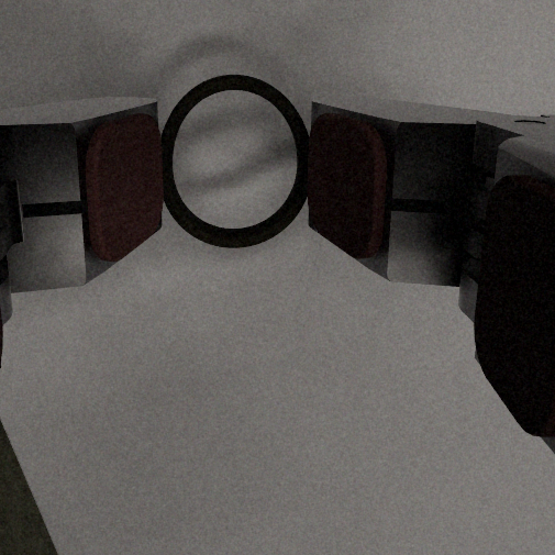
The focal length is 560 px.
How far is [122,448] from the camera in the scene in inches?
8.54

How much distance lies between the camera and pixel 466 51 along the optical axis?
0.170 m

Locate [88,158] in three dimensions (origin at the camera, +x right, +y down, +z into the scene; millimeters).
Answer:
(-37, -23, 105)

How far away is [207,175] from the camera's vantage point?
0.584 feet

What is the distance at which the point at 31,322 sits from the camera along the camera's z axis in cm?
19.3

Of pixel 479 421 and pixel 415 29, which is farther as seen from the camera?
pixel 479 421

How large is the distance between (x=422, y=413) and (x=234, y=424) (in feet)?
0.229

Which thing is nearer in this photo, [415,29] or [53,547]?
[415,29]

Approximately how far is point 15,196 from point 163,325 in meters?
0.102

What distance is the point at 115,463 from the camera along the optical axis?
0.719ft

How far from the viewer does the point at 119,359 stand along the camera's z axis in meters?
0.202

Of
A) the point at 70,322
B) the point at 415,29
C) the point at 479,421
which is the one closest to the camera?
the point at 415,29

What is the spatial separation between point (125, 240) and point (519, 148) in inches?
3.17

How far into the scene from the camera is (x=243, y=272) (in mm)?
193

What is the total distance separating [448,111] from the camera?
0.119m

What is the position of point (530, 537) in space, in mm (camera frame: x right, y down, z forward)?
(100, 100, 253)

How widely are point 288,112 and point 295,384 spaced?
107 millimetres
